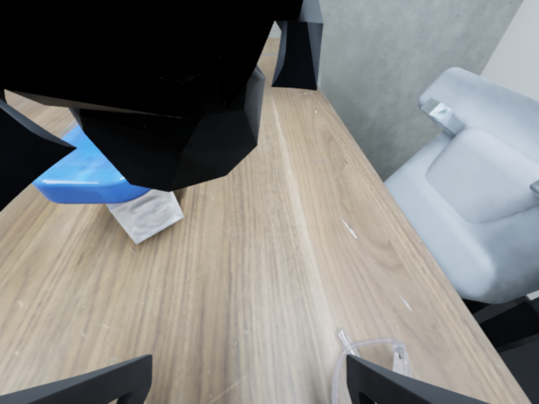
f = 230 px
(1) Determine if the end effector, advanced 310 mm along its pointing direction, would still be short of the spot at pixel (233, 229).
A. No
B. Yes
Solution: A.
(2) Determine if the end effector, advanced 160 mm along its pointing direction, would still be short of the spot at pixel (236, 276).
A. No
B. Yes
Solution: A.
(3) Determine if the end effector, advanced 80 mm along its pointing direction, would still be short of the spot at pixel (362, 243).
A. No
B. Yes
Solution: B.
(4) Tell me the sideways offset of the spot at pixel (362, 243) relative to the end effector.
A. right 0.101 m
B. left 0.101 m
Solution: A.
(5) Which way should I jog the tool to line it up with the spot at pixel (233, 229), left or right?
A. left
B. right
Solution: A.
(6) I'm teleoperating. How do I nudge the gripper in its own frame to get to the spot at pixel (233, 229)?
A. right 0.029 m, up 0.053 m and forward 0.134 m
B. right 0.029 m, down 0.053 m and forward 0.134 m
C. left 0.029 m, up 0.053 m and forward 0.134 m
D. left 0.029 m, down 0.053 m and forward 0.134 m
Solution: C.
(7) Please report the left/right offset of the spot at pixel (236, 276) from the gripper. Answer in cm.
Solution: left 2.0 cm
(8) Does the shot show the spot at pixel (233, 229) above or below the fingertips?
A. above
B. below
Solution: A.
